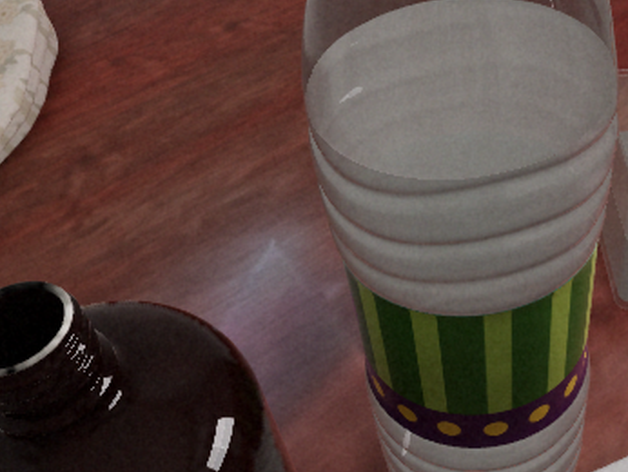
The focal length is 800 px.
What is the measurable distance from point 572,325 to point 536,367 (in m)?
0.013

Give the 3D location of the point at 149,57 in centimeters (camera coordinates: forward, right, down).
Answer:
(50.8, -9.7, -10.6)

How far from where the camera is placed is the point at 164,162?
43.0 centimetres

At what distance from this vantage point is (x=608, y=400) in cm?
27.9

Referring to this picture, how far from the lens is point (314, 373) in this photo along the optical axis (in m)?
0.315

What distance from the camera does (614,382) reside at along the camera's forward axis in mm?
284

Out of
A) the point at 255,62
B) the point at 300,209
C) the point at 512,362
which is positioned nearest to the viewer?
the point at 512,362

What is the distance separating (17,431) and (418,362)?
0.285 feet

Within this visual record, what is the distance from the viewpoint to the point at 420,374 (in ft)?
0.630

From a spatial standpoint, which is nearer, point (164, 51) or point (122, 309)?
point (122, 309)

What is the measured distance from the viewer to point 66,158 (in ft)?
1.468

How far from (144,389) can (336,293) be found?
0.182 metres

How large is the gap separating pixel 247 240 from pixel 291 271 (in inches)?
1.22

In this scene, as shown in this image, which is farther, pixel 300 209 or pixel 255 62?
pixel 255 62

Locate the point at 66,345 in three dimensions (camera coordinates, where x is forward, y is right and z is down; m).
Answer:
(0.150, -0.044, 0.020)

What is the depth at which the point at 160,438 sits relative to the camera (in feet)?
0.524

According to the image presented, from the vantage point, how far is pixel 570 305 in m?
0.180
